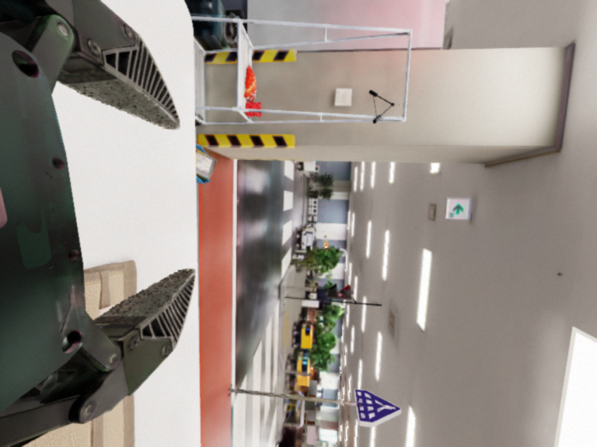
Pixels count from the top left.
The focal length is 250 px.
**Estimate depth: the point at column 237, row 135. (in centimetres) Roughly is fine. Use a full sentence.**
The point at column 237, row 135 lies at roughly 199 cm from the camera.

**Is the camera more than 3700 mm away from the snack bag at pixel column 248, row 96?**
no

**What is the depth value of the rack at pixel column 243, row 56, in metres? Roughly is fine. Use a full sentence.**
Measured from the camera, the rack at pixel column 243, row 56 is 1.68 m away.

